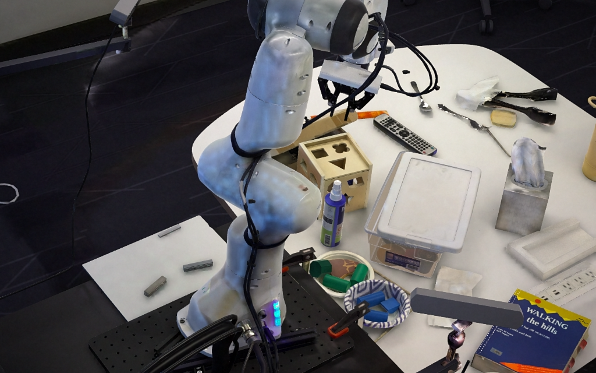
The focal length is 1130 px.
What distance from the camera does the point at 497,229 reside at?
2850mm

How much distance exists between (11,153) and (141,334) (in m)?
2.020

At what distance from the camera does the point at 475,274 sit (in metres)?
2.686

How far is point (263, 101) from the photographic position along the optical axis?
1.956 metres

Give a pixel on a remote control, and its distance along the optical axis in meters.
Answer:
(413,146), 3.056 meters

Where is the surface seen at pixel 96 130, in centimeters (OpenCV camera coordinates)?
(-75.9, -21.1, 427.0)

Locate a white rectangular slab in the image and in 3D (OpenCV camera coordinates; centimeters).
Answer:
(531, 249), at (57.3, 15.4, 278.7)

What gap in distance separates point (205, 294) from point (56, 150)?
2.094 meters

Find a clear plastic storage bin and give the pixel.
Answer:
(389, 247)

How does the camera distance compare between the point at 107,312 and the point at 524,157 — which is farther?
the point at 524,157

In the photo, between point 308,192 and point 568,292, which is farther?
point 568,292

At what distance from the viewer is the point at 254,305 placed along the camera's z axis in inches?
86.74

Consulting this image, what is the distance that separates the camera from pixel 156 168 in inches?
162.23

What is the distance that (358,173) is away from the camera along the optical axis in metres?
2.790

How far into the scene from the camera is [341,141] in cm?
287.3

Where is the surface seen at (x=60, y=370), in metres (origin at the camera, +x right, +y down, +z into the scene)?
(-0.467, 0.362, 2.227)

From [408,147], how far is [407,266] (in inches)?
18.73

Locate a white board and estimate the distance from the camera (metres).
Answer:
(171, 278), 2.429 metres

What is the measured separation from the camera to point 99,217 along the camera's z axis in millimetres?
3901

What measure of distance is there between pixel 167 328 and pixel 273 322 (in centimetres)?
22.4

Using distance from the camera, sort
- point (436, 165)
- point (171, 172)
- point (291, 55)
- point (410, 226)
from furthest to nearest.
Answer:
point (171, 172) → point (436, 165) → point (410, 226) → point (291, 55)
